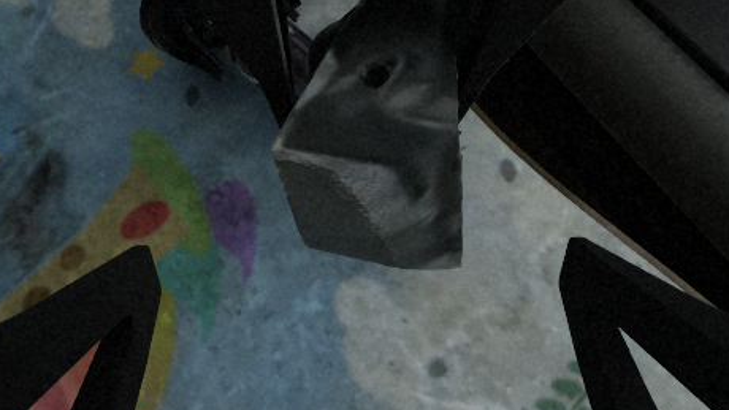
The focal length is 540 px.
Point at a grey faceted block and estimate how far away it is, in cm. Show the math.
Location: (370, 105)
Opposite edges: (287, 117), (458, 117)
Apparent size = 458 - 287 = 171 px
True size ≈ 4.6 cm
Distance from the camera = focal length * true size / apparent size = 540 * 4.6 / 171 = 14.5 cm
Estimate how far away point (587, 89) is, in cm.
38.5
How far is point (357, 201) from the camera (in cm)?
15.5
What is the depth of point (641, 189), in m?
0.402
